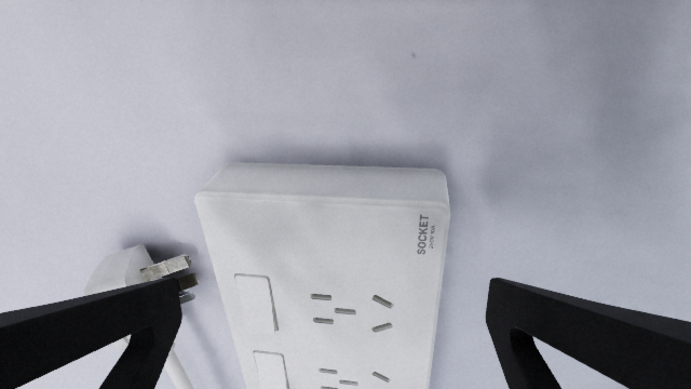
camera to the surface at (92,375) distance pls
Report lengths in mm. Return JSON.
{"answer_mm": 237}
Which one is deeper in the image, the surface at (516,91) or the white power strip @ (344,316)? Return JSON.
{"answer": "white power strip @ (344,316)"}
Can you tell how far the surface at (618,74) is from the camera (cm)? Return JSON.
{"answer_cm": 10.6}
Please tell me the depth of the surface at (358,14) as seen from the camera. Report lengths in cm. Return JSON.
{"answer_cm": 10.9}
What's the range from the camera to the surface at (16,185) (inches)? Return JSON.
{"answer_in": 6.5}
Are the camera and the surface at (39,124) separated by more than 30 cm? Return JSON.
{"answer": false}
